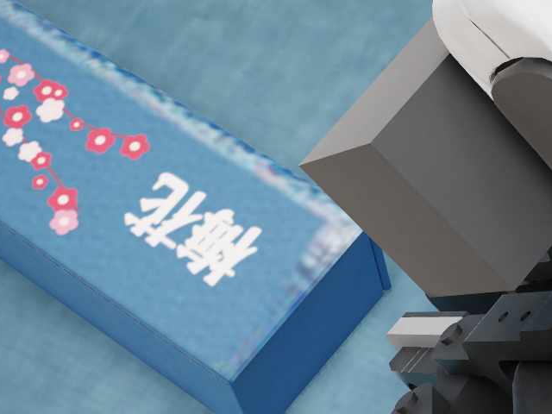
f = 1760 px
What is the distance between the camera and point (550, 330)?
0.290 metres
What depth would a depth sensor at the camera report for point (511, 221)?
0.209 metres
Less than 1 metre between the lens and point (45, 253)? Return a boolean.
true
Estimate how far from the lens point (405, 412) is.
0.336 metres
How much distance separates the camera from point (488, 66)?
0.201 metres
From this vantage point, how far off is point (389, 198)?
0.214 metres
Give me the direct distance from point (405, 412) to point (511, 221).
0.132 metres
